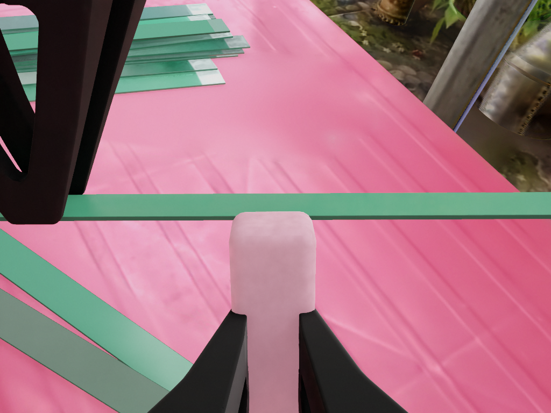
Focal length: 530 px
The heaped green strip at pixel (198,80) — left of the gripper or not?
yes
Left or right: which way must the jaws travel to line up with the green strip at pixel (402,203)? Tell me briefly.
Hmm, right.
Along the approach axis only, how far from the fingertips to the heaped green strip at pixel (198,80), in inches? Tell me briefly.
Still 11.7 inches.
